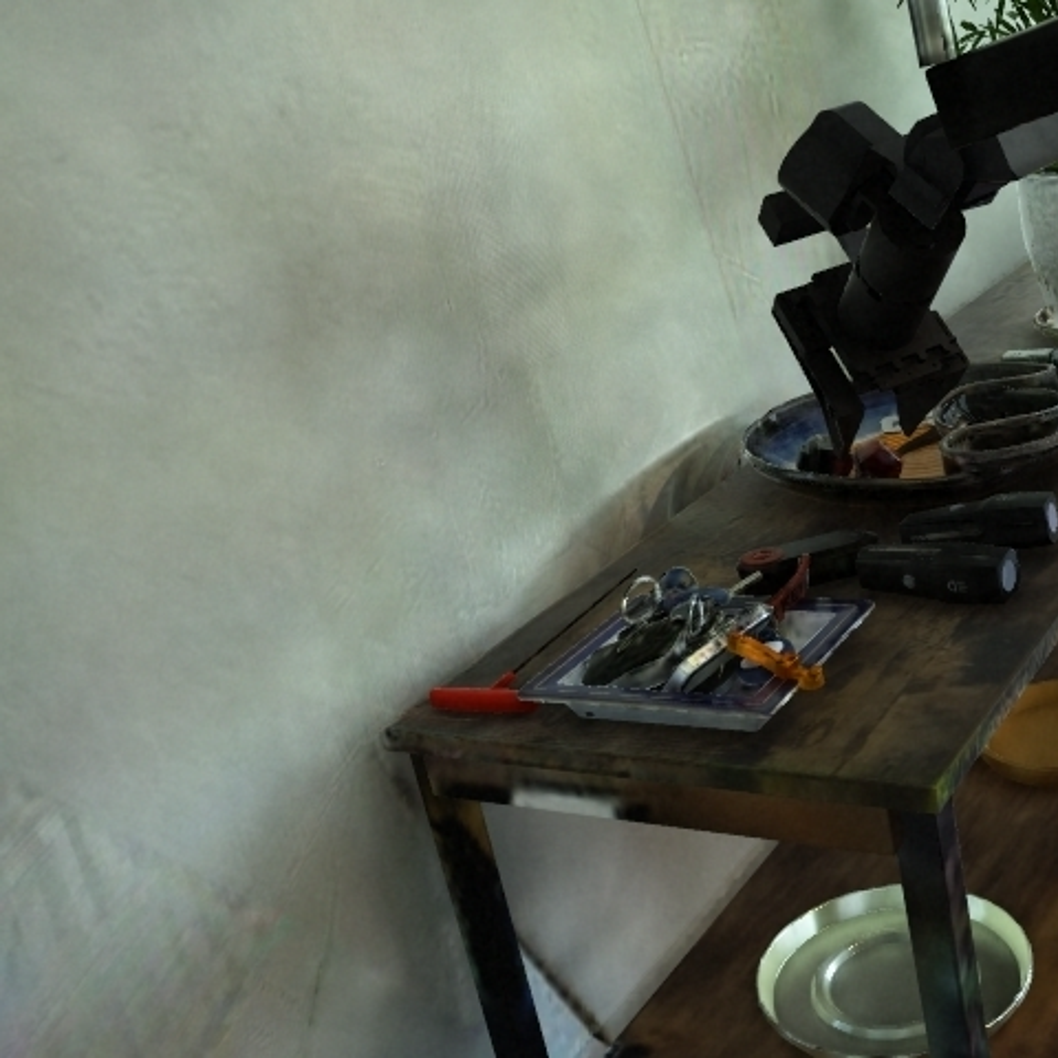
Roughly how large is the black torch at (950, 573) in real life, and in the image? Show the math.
Real span ≈ 10.4 cm
Opposite edges: (857, 573), (1020, 573)
Span in the image = 1020 - 857 = 163 px
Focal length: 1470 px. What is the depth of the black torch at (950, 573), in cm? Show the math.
Distance = focal length × real span / span in the image = 1470 × 10.4 / 163 = 93.8 cm
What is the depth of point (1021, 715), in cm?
143.5
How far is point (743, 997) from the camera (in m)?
1.119
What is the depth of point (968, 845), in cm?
125.5
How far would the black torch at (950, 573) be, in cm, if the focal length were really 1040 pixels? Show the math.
Distance = focal length × real span / span in the image = 1040 × 10.4 / 163 = 66.4 cm
